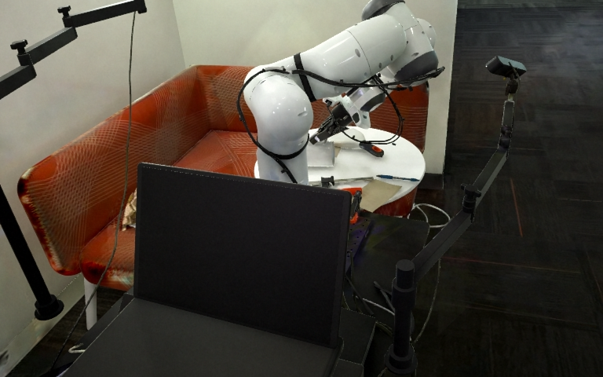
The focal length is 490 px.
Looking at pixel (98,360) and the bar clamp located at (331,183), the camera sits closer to pixel (98,360).
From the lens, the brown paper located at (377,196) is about 1.54 m away.
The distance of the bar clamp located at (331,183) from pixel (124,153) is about 1.01 m.
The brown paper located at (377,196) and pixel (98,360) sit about 1.00 m from each other.
